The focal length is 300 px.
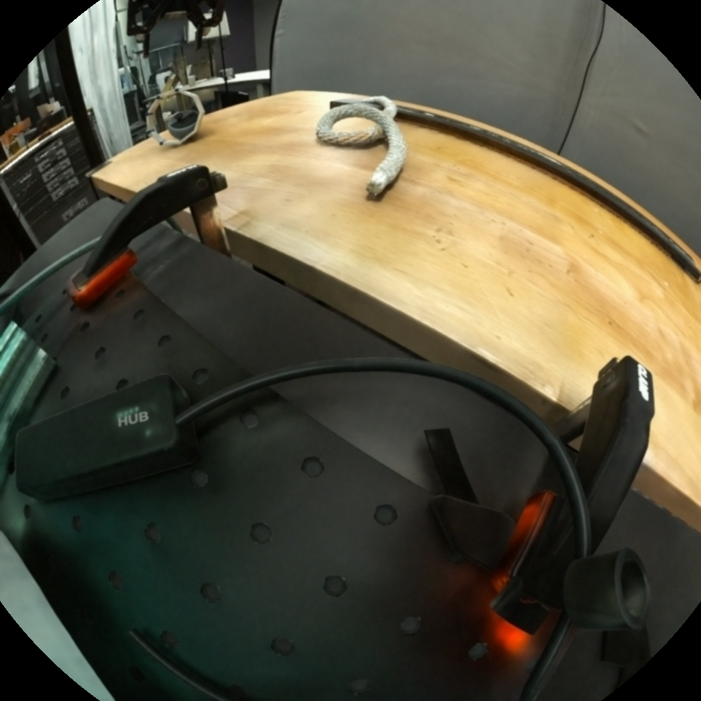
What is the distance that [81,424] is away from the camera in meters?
0.067

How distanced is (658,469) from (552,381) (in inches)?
3.70

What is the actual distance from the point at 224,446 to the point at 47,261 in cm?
25.7

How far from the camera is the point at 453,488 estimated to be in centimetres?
7.6

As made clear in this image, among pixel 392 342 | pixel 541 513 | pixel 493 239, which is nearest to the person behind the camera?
pixel 541 513

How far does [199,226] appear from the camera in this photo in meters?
0.152

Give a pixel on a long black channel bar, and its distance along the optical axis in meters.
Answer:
[516, 148], 0.299 meters

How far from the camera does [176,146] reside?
12.40 inches

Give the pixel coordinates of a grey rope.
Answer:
(399, 146)

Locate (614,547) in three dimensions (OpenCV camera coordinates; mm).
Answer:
(109, 82, 68)

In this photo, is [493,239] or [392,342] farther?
[392,342]

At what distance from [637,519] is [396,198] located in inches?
9.90

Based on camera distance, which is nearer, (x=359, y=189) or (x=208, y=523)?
(x=208, y=523)

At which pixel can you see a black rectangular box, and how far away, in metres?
[144,435], 0.069 metres

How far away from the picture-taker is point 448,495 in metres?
0.074

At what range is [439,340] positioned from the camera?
138 mm

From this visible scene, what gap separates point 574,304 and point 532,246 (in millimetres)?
58

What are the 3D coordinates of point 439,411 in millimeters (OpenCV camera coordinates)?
(32, 22, 103)

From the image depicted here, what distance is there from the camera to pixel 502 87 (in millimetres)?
449

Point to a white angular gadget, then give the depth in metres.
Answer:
(181, 124), 0.298 metres

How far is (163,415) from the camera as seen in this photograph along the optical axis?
73 millimetres
